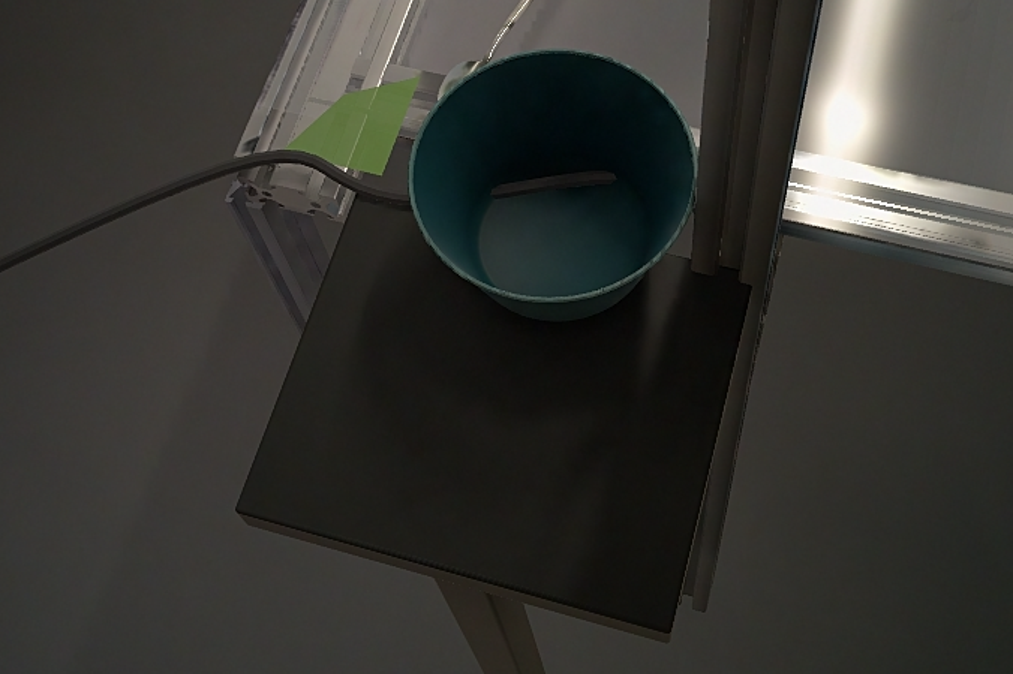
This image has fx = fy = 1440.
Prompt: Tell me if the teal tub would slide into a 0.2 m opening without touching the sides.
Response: Yes.

